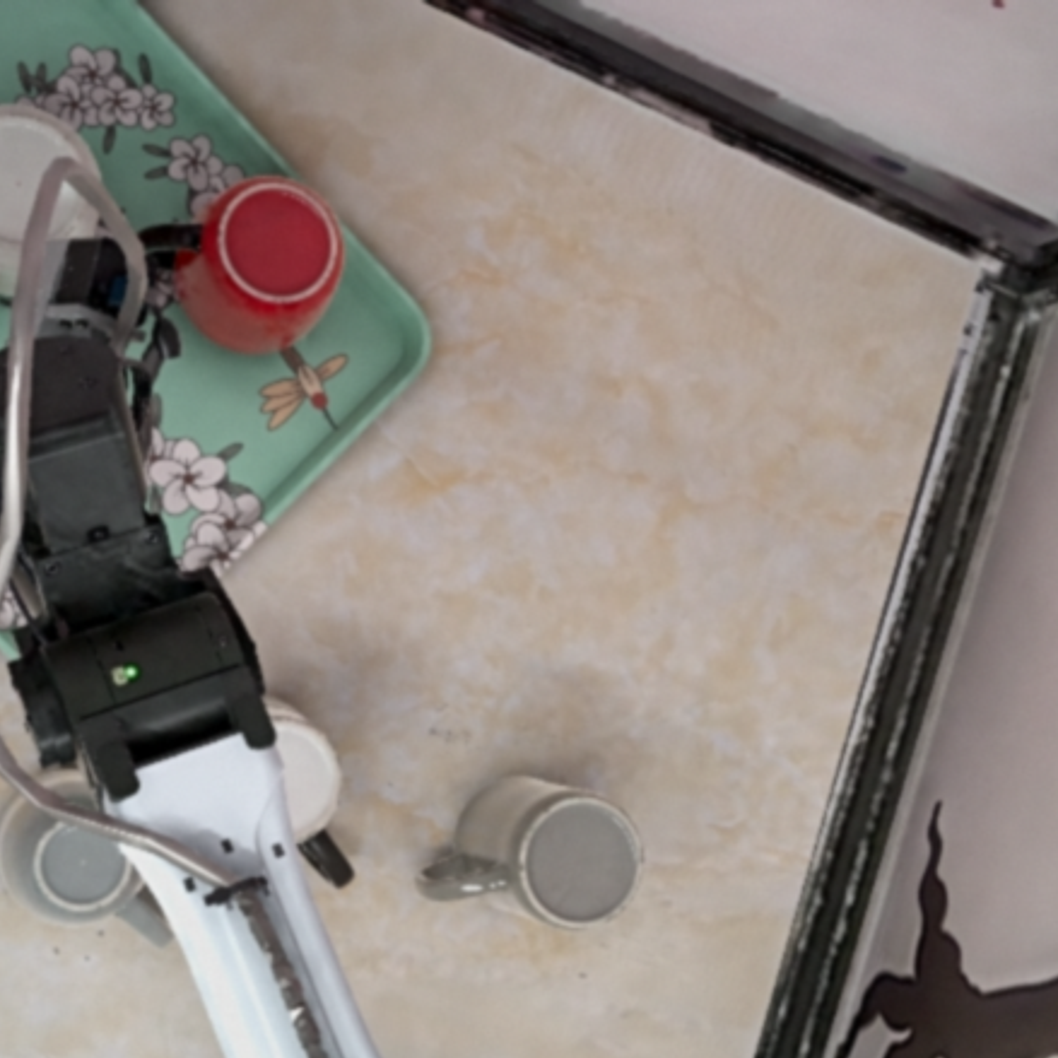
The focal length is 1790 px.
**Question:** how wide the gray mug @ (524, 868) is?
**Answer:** About 7.5 centimeters

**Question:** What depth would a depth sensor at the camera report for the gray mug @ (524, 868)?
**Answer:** About 96.7 centimeters

